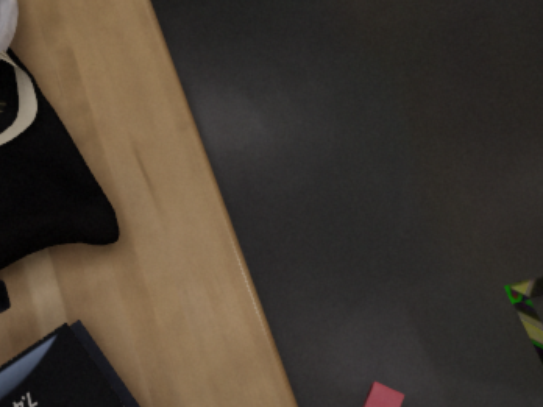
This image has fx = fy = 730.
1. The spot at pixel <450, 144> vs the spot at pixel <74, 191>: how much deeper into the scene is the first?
1.38 meters
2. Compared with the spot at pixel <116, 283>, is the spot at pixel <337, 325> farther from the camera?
yep
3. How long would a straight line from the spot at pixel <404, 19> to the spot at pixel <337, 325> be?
0.95 meters
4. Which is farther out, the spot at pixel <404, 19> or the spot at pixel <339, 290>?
the spot at pixel <404, 19>
